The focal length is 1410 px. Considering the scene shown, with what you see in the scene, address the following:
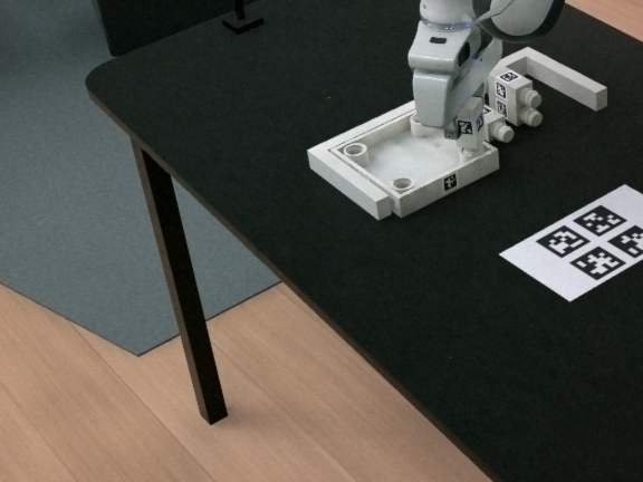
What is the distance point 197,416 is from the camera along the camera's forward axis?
8.756 feet

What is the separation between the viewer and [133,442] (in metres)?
2.635

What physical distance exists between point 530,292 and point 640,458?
294 mm

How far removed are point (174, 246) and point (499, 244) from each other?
2.641 feet

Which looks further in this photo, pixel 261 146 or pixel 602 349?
pixel 261 146

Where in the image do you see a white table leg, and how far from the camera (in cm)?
(509, 88), 194.2 cm

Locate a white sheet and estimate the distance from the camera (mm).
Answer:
(618, 230), 1744 mm

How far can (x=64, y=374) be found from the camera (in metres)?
2.823

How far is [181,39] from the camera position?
2319 mm

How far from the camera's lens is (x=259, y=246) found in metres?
1.821

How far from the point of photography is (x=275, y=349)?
9.173 feet

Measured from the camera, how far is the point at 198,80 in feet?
7.212

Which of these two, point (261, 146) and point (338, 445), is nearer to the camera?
point (261, 146)

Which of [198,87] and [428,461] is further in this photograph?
[428,461]

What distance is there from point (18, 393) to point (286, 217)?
1.132m

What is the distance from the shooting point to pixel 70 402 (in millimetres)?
2752

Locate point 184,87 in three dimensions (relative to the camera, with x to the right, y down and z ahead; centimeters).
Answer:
(-21.2, -23.8, 218.7)

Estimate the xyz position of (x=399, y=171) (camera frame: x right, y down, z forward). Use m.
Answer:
(0.104, -0.094, 1.903)

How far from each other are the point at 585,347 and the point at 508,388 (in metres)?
0.107
